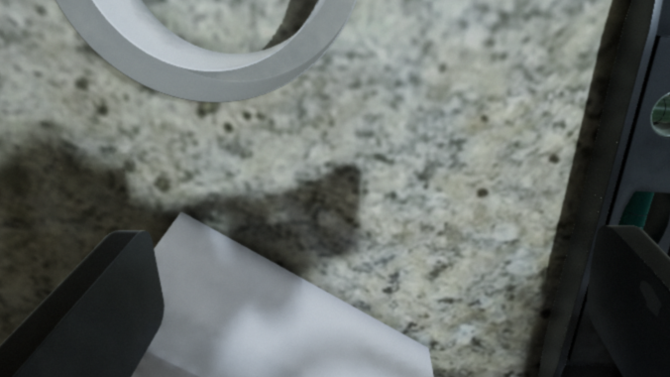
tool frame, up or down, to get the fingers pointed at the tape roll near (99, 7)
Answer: up
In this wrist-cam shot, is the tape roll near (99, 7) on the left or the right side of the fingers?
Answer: left
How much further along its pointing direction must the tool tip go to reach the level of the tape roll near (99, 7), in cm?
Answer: about 5.6 centimeters
